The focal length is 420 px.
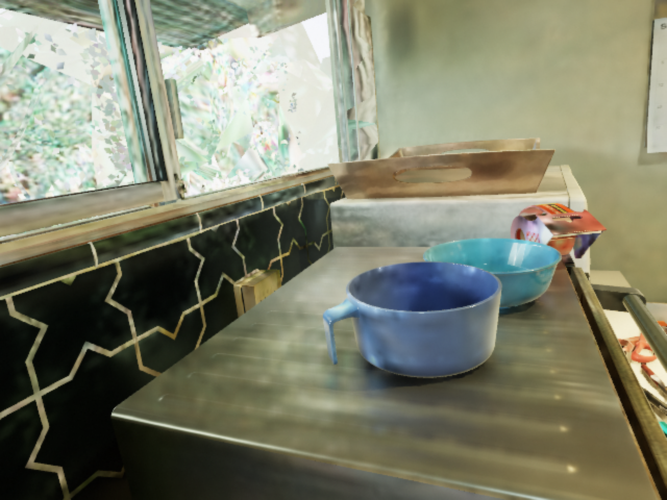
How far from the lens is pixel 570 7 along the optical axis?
1034 millimetres

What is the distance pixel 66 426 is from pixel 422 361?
1.117ft

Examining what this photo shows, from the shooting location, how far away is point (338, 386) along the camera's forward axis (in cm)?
27.6

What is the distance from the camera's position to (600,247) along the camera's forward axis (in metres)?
1.147

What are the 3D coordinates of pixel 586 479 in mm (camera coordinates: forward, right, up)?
(186, 111, -101)

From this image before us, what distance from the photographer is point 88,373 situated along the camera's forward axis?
41.1 centimetres

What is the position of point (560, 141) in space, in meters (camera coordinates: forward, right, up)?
(1.117, 0.596, 0.286)

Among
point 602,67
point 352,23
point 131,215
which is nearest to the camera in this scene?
point 131,215

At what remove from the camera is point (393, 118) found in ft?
4.156

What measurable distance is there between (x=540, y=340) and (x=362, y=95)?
1.109m

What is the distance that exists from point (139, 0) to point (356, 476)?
2.010 ft

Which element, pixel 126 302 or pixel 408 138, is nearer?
pixel 126 302

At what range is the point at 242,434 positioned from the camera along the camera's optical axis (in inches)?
9.45

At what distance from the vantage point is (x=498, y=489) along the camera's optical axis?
0.189m

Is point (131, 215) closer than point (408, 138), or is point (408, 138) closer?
point (131, 215)

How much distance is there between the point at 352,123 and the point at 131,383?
3.432ft

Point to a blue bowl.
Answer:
[393,314]

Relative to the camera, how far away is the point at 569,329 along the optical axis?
1.054 ft

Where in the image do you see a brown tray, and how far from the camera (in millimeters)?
(510,165), 631 millimeters
